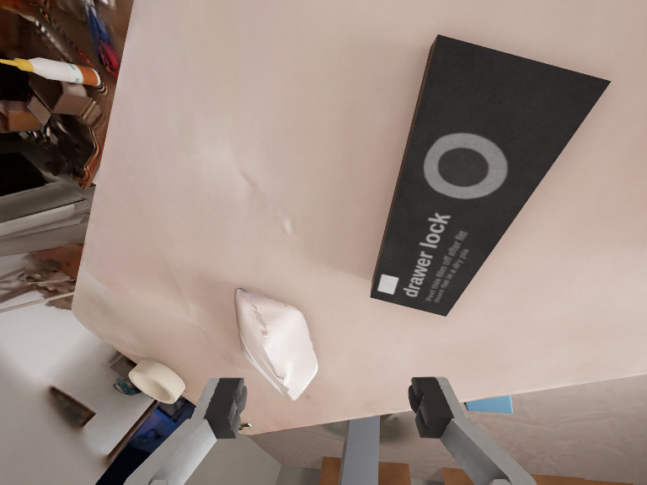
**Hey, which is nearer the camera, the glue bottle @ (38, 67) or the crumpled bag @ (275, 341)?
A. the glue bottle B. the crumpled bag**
B

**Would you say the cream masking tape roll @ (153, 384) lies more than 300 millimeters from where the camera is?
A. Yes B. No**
A

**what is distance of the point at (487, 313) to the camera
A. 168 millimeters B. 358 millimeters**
A

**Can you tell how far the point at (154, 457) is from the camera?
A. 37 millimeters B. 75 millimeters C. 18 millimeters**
B

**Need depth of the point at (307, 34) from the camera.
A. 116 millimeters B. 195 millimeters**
A

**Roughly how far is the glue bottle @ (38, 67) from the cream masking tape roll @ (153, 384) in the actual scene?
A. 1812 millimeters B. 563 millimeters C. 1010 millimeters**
C

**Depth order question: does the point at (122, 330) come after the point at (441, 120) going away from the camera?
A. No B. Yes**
B

